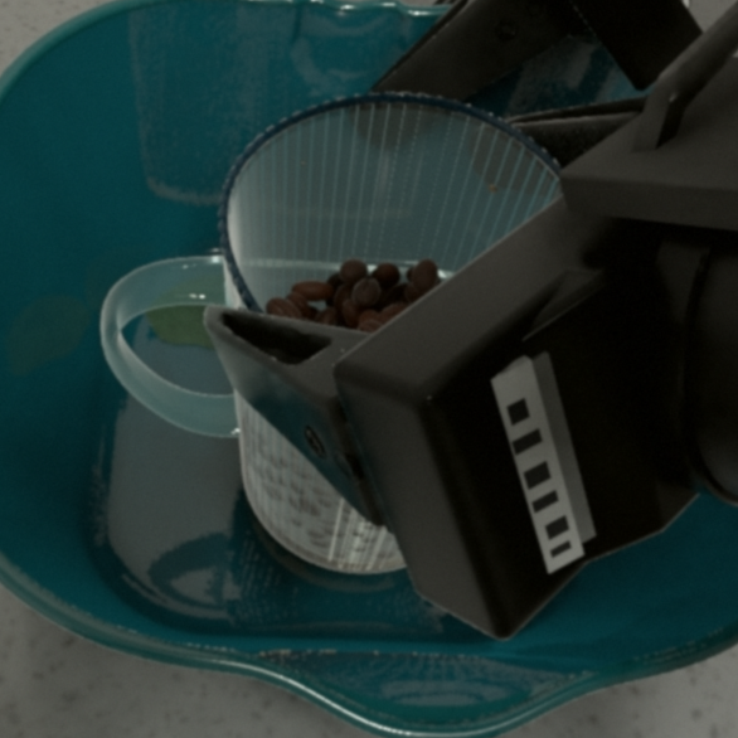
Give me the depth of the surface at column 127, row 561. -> Approx. 0.301 metres
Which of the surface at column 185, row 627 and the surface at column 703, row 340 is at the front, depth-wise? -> The surface at column 703, row 340
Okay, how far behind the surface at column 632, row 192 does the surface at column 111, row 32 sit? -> Approx. 0.159 metres
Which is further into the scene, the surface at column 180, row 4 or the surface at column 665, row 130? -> The surface at column 180, row 4
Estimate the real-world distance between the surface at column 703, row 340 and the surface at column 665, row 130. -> Approx. 0.031 metres
